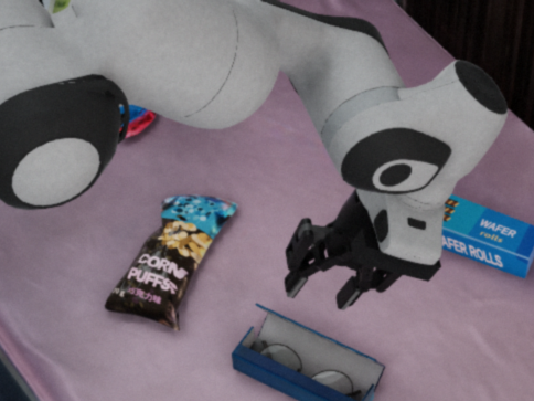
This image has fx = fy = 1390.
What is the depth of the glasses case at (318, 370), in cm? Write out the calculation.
True size ≈ 16.9 cm
Endpoints: (244, 335), (374, 398)
Size in pixels = √((374 - 244)² + (398 - 335)²) = 144 px
Depth = focal length × true size / size in pixels = 1390 × 16.9 / 144 = 163.1 cm
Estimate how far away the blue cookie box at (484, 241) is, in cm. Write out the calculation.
True size ≈ 6.5 cm
Endpoints: (477, 261), (496, 211)
Size in pixels = √((496 - 477)² + (261 - 211)²) = 53 px
Depth = focal length × true size / size in pixels = 1390 × 6.5 / 53 = 170.5 cm
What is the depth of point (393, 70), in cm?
133.8
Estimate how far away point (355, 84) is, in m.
1.31
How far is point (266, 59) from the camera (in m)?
1.13
